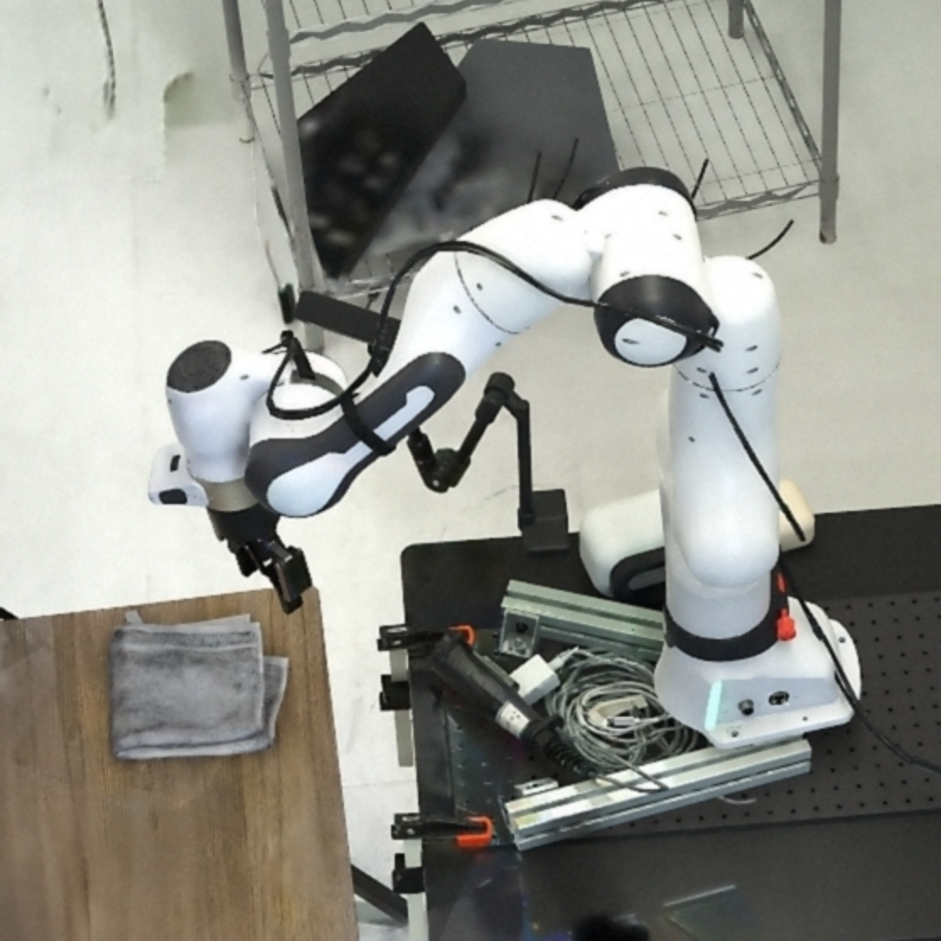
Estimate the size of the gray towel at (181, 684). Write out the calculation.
Actual span ≈ 19.6 cm
Opposite edges: (110, 684), (286, 684)
Apparent span = 286 − 110 = 176 px
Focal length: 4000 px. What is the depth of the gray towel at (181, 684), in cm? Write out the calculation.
Depth = focal length × actual span ÷ apparent span = 4000 × 19.6 ÷ 176 = 445.5 cm
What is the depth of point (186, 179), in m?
6.024
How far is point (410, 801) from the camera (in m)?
5.242
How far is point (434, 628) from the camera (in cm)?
447.2
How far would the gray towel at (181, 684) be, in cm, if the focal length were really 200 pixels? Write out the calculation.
Depth = focal length × actual span ÷ apparent span = 200 × 19.6 ÷ 176 = 22.3 cm
